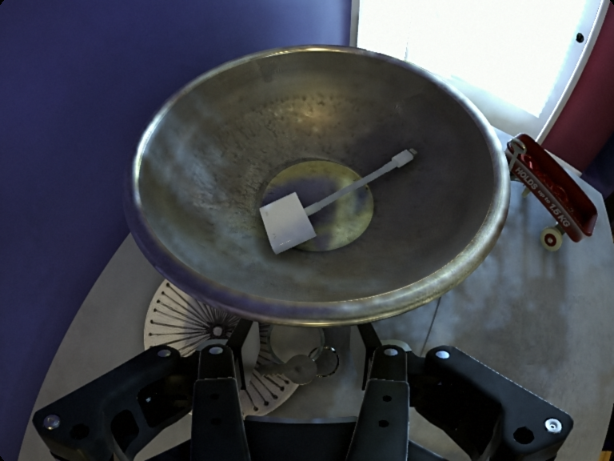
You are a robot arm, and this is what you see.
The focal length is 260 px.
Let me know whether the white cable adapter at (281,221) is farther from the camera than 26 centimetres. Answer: No.
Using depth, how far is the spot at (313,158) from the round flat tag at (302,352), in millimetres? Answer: Around 144 millimetres.
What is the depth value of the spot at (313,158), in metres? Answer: Around 0.204 metres.
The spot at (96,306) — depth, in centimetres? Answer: Around 14.6 centimetres.
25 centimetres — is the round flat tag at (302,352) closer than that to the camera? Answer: Yes.
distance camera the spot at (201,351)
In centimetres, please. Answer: Around 8.0 centimetres.
